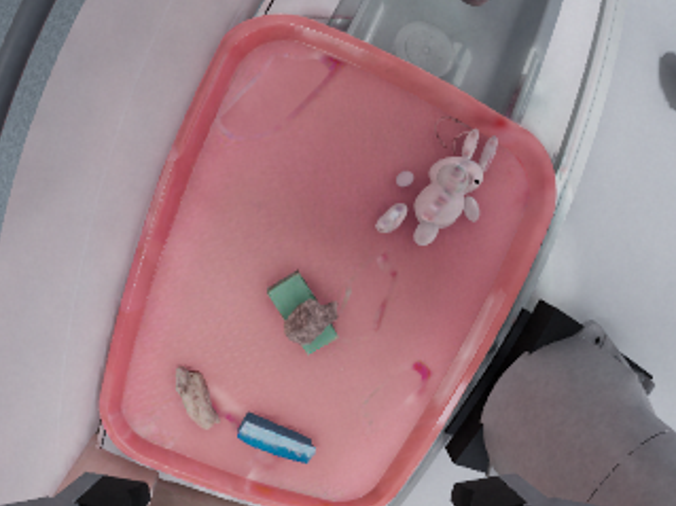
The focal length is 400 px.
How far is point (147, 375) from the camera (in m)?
0.335
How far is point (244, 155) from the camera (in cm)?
29.3
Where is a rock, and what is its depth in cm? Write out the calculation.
Location: (318, 316)
Opposite edges: (288, 340), (324, 304)
Apparent span = sqrt((324 - 288)**2 + (340 - 304)**2) = 51 px
True span ~ 3.8 cm
Distance from the camera = focal length * true span / apparent span = 400 * 3.8 / 51 = 29.8 cm
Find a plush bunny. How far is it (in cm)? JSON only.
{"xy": [446, 210], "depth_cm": 27.7}
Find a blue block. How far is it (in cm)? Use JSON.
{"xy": [268, 432], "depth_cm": 33.1}
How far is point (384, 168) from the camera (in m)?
0.299
